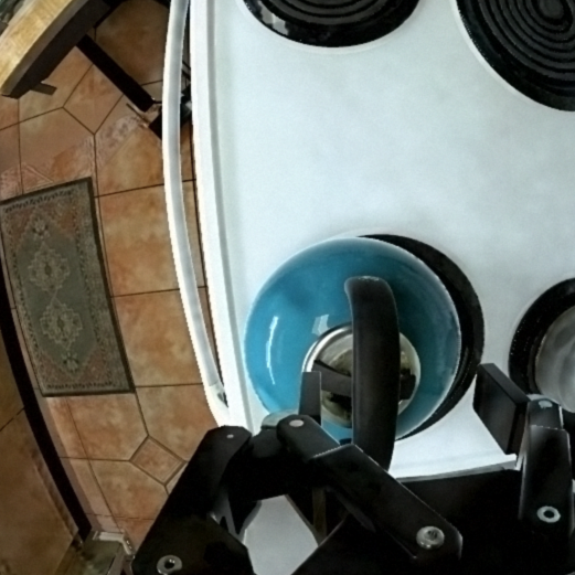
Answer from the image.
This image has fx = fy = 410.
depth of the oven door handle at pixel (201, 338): 500 mm
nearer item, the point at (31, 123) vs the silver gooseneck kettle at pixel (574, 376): The silver gooseneck kettle at pixel (574, 376)
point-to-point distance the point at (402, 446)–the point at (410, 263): 256 mm
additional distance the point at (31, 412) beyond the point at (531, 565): 1381 mm
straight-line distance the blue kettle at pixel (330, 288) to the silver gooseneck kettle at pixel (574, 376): 282 mm
